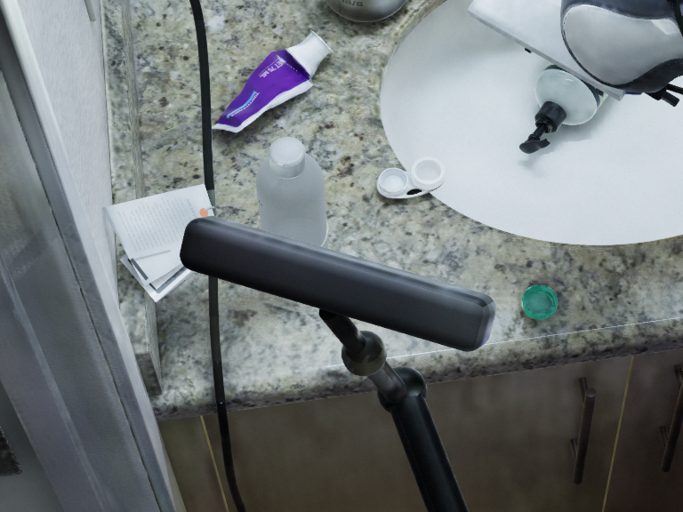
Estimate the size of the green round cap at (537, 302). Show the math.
True span ≈ 3.1 cm
Opposite edges: (522, 302), (557, 302)
Span in the image = 557 - 522 = 35 px
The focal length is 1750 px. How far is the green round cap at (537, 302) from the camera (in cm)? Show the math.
Distance from the camera = focal length × true span / span in the image = 1750 × 3.1 / 35 = 155.0 cm
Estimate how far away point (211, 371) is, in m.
1.510
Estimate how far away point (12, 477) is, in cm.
147.2
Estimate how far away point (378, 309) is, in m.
0.924
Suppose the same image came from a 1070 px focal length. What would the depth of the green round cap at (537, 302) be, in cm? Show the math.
Distance from the camera = focal length × true span / span in the image = 1070 × 3.1 / 35 = 94.8 cm
